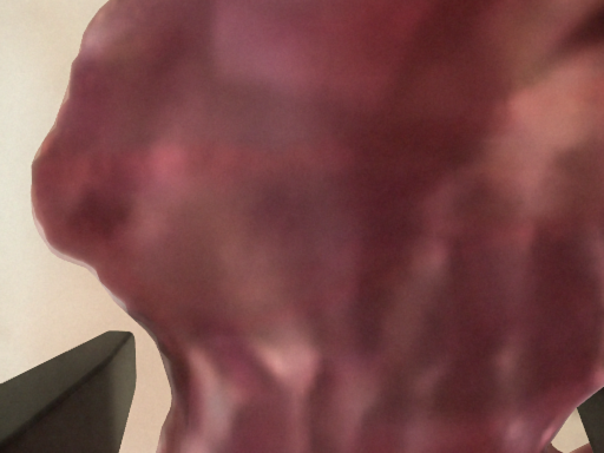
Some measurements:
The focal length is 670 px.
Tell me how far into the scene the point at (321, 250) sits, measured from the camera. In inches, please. 3.6in
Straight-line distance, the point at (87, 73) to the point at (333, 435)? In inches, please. 2.3in
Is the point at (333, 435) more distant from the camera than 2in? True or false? true
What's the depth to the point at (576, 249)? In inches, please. 3.5in
